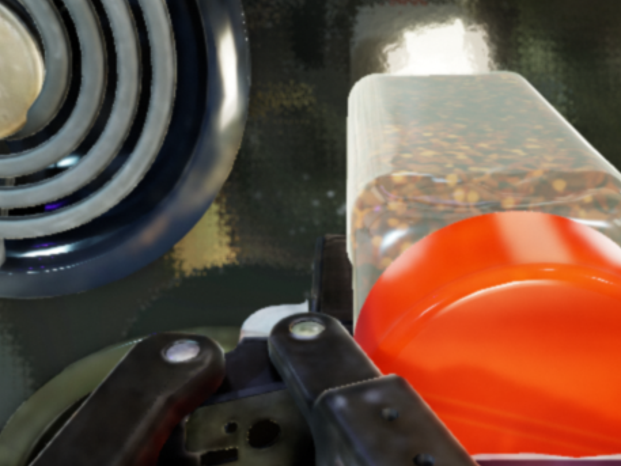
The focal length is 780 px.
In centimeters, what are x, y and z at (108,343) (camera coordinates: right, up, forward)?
(-8.3, -4.5, 32.4)

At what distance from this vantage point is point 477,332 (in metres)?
0.115

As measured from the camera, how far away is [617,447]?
0.122 meters

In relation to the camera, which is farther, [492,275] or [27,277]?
[27,277]

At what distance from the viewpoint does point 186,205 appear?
294 mm

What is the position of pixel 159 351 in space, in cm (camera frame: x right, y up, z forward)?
(-2.2, -1.7, 11.6)

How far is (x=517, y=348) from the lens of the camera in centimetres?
11.6

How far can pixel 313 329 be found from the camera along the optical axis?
0.119 metres

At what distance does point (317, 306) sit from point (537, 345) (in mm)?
38

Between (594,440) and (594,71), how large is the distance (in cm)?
18.1

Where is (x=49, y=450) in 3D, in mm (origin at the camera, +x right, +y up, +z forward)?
(-31, -26, 95)

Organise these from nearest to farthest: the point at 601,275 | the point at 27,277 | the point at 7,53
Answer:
1. the point at 601,275
2. the point at 7,53
3. the point at 27,277

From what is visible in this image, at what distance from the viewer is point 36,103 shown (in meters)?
0.273

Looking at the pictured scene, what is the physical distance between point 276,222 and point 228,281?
3.2 centimetres

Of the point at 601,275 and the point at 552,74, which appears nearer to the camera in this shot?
the point at 601,275

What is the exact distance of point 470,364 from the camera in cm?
11.7

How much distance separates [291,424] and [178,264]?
195mm

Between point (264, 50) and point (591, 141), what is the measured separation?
0.401ft

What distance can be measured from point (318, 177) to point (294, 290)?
4.8 centimetres

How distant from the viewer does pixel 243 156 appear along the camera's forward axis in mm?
289

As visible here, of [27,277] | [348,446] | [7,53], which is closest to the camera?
[348,446]

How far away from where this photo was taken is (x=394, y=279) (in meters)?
0.129
